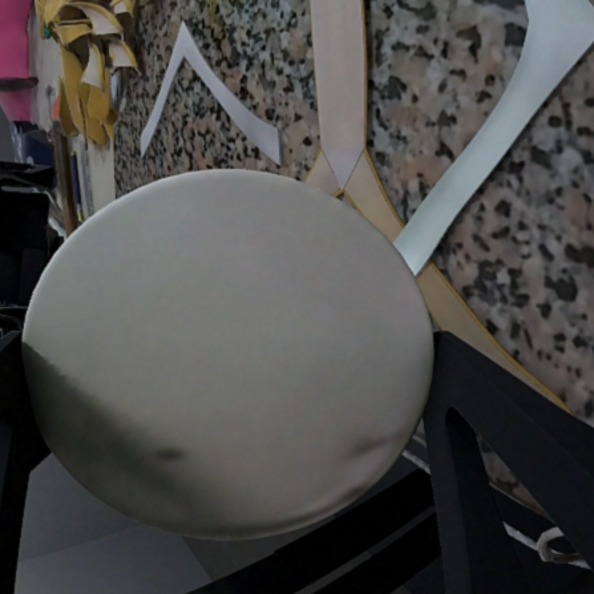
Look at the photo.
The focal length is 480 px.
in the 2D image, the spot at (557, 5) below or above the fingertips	above
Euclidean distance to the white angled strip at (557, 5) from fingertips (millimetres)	136
